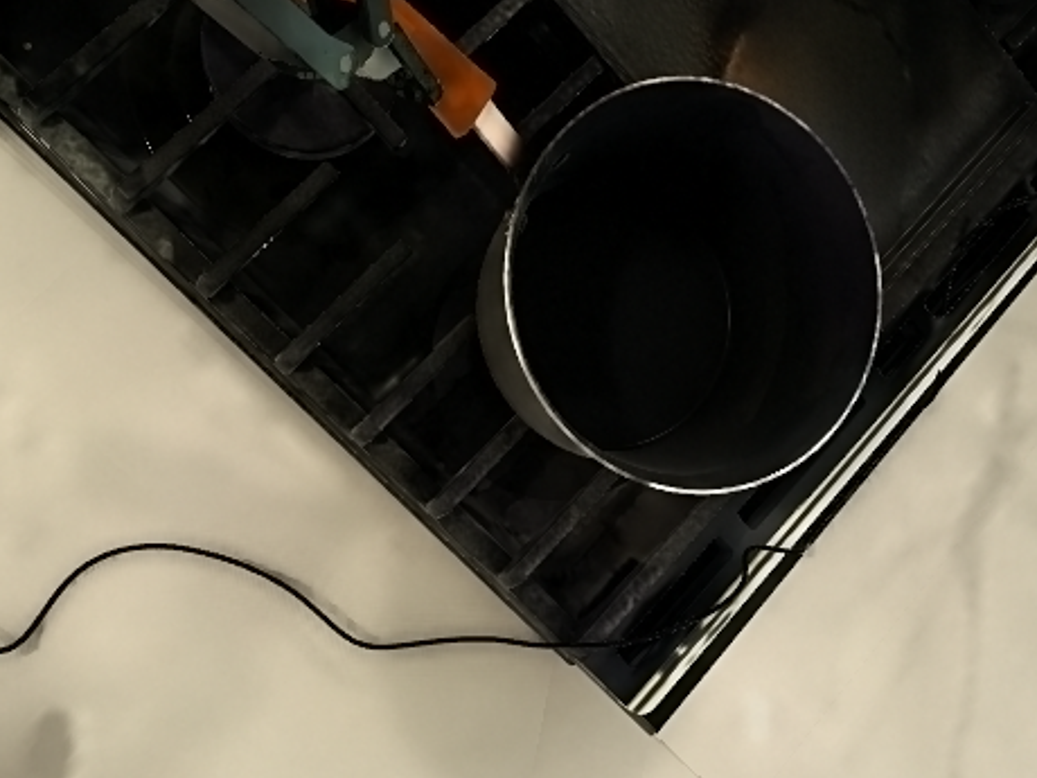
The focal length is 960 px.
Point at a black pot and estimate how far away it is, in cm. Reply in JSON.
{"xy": [672, 328], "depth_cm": 57.6}
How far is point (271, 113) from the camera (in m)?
0.54
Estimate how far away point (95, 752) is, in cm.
51.8
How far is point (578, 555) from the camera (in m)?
0.63
